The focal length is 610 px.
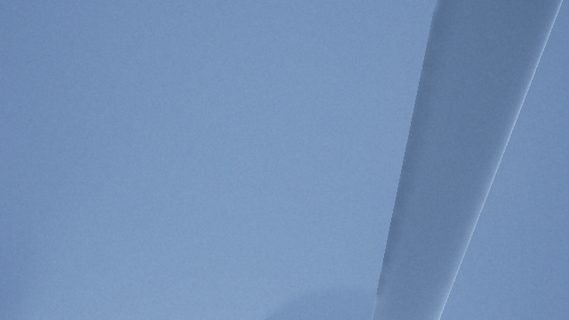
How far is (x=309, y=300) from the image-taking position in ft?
0.401

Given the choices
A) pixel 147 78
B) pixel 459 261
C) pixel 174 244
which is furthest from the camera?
pixel 174 244

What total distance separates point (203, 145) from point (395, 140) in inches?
1.09

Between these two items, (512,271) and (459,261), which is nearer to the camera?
(459,261)

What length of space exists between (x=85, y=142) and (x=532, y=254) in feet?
0.213

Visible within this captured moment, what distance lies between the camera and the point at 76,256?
6.6 centimetres

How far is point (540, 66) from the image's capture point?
70mm

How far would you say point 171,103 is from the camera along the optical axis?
0.228 feet

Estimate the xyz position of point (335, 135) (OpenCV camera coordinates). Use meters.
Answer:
(0.007, -0.003, 0.086)

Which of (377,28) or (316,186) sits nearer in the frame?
(377,28)

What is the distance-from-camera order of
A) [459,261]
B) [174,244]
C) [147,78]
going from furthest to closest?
[174,244] > [147,78] > [459,261]

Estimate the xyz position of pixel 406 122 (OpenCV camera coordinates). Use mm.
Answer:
(17, -5, 84)

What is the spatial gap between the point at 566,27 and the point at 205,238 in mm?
56

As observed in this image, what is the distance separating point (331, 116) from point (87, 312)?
40 millimetres

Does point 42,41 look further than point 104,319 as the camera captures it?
No

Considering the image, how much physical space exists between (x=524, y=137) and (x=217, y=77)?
0.039m

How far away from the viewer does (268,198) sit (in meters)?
0.093

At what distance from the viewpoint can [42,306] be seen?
0.198 ft

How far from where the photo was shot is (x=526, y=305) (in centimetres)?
9.7

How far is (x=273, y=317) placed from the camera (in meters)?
0.122

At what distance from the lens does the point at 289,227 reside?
101 millimetres

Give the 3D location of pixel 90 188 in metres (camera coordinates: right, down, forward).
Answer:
(-0.021, 0.003, 0.065)
